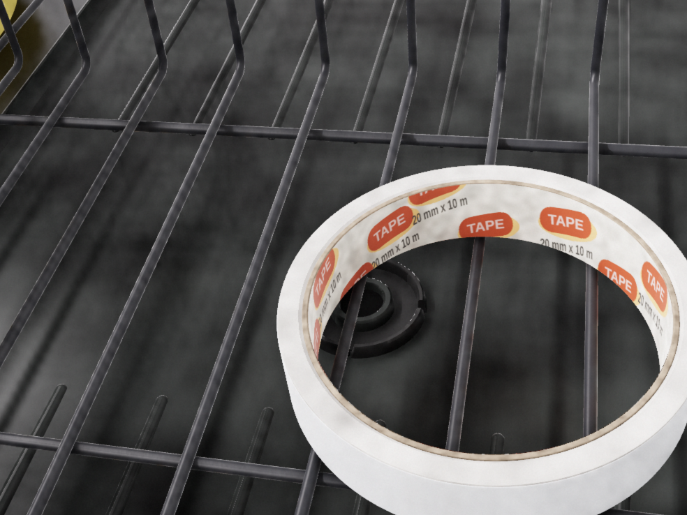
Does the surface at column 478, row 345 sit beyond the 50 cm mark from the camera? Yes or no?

no

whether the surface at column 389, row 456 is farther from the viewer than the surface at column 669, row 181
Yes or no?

no

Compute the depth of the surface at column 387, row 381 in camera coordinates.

24.3 cm

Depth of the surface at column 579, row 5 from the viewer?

36.3 cm

